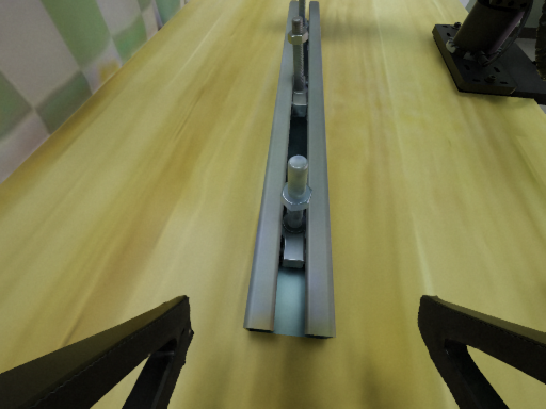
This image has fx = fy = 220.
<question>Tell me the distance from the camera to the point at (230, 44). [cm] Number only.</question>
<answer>40.4</answer>
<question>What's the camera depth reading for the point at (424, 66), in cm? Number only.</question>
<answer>36.2</answer>
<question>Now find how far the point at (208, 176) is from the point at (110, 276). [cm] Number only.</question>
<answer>12.4</answer>
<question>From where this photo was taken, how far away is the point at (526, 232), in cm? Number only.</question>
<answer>20.5</answer>
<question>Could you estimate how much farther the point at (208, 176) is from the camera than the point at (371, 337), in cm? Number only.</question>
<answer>7.9</answer>
